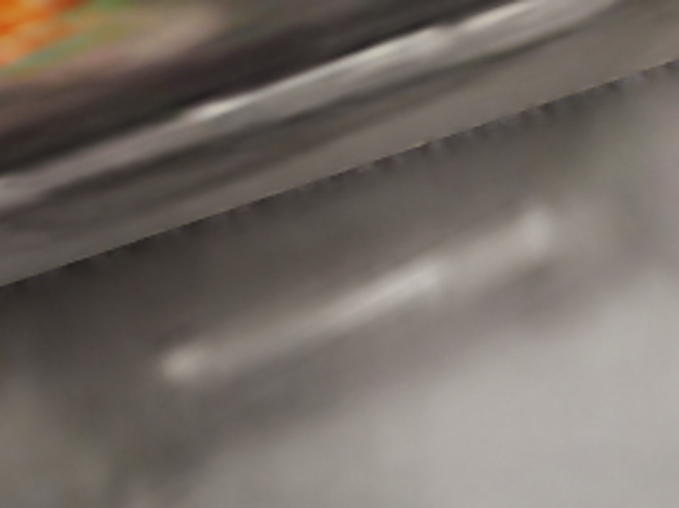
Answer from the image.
[request] How far is pixel column 9, row 290 from me, looking through this camera? Reply in plain English.
[reply] About 0.129 meters.
[request] What is the true 3D distance from pixel column 558, row 14 to pixel column 231, row 413? Reply in plain English.
[reply] Close to 0.048 meters.
[request] Depth-wise, which is further back, pixel column 558, row 14 or pixel column 293, row 189? Reply in plain English.
[reply] Pixel column 293, row 189 is the more distant one.
[request] What distance separates pixel column 70, row 199 from pixel column 68, row 326? Reply in plain English.
[reply] About 0.020 meters.
[request] Give me the depth of pixel column 491, row 264. Reply in plain English.
[reply] Roughly 0.124 meters from the viewpoint.
[request] Where along the depth axis is pixel column 231, row 413, counting from the camera? Reply in plain English.
[reply] I'd estimate 0.124 meters.
[request] How far back from the lens is pixel column 68, row 326? Reply in plain English.
[reply] I'd say 0.128 meters.
[request] Give me the depth of pixel column 70, row 199. Reply in plain English.
[reply] The camera is 0.112 meters from pixel column 70, row 199.
